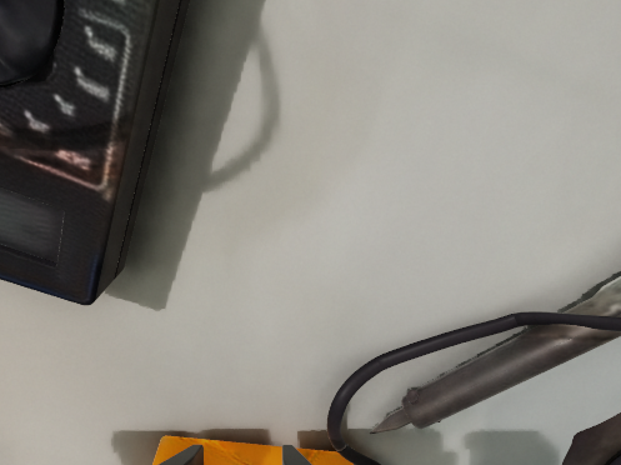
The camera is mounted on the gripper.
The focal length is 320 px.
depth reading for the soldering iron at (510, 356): 11 cm.
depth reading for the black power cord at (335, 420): 12 cm.
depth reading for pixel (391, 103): 9 cm.
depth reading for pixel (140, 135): 7 cm.
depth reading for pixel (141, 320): 11 cm.
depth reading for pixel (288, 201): 10 cm.
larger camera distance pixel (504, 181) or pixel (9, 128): Pixel (504, 181).
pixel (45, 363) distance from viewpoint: 11 cm.
